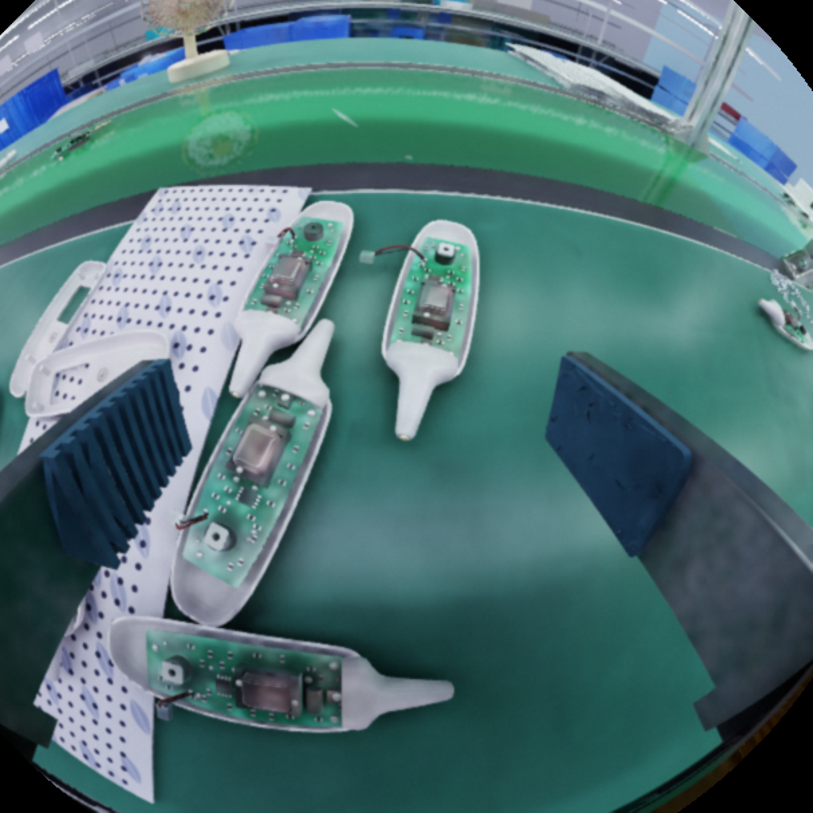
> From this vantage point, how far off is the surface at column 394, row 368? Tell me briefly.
Close to 129 mm.
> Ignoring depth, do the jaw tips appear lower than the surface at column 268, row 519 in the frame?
No.
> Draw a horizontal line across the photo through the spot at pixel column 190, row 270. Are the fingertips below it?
Yes.
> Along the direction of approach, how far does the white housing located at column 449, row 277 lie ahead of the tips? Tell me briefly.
That'd be 87 mm.
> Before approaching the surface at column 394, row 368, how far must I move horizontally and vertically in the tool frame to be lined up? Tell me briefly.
Move the gripper 11 mm right and 12 mm down.
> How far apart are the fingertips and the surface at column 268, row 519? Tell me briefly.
I estimate 58 mm.
